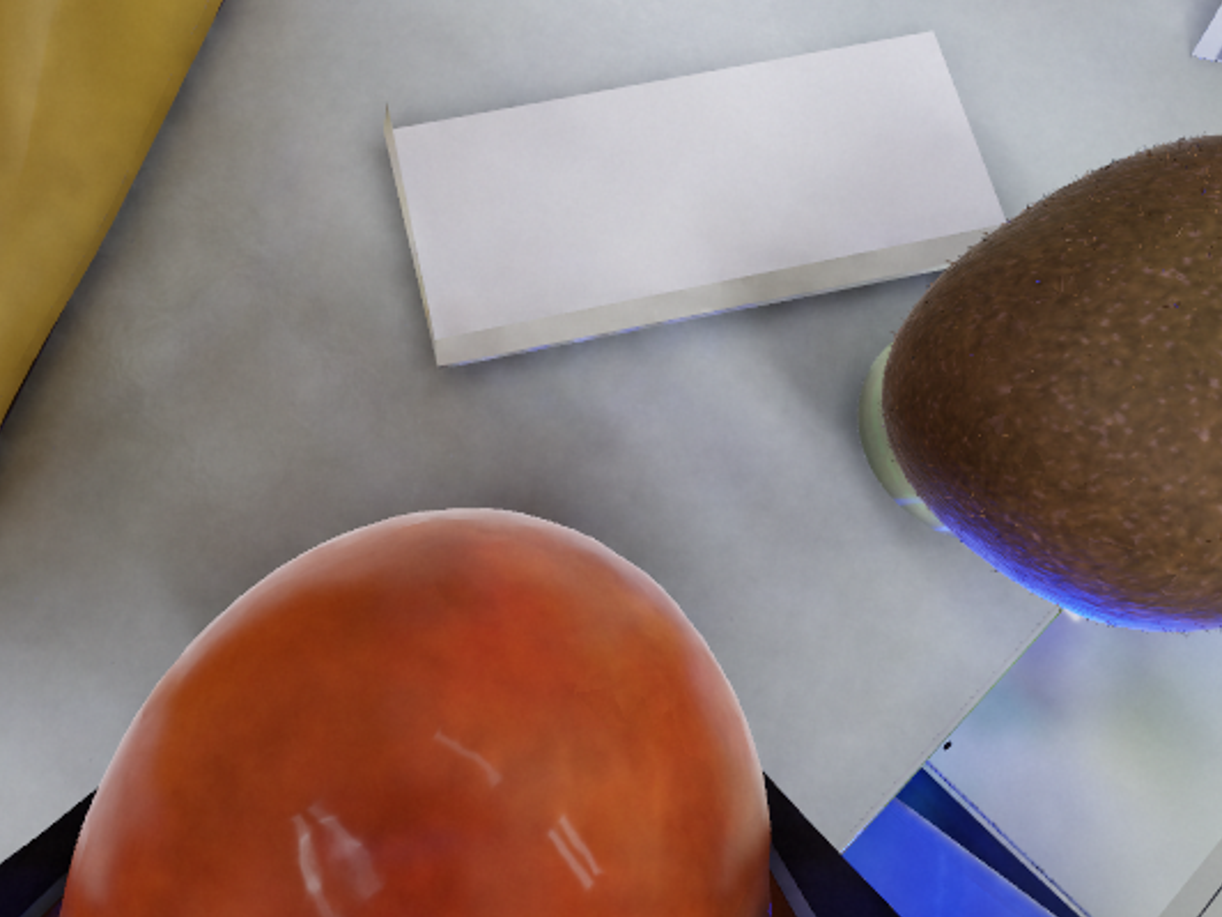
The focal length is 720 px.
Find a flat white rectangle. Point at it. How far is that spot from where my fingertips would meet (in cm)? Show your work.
Where the fingertips would meet: pixel (446, 770), depth ≈ 9.5 cm
Flat white rectangle: pixel (823, 132), depth ≈ 15.3 cm
Forward = object depth - fingertip depth = 15.3 - 9.5 = 5.8 cm
Right of the fingertips ≈ 7.4 cm
Down from the fingertips ≈ -10.4 cm
Straight-line distance = √(forward² + right² + down²) = √(5.8² + 7.4² + (-10.4)²) = 14.0 cm
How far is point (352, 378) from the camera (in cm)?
14.6
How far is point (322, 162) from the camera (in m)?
0.16
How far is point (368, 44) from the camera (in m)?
0.16
